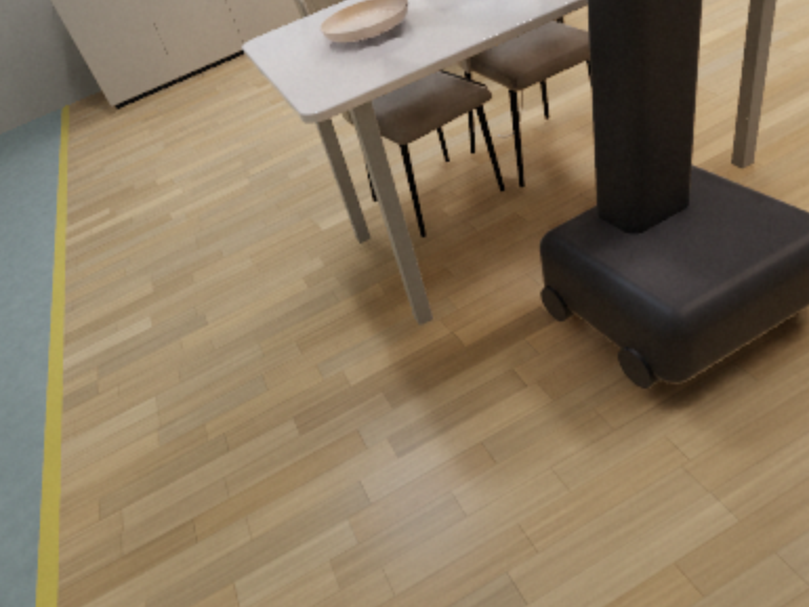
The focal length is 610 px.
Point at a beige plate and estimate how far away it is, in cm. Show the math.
Position in the image: (366, 15)
Edge pixels: (323, 33), (407, 5)
Apparent span = sqrt((407 - 323)**2 + (33 - 5)**2) = 89 px
Physical span ~ 23.2 cm
Depth = focal length * physical span / apparent span = 610 * 23.2 / 89 = 159.0 cm
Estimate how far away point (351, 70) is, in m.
1.370
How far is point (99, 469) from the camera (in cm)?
170.1
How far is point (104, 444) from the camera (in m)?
1.770
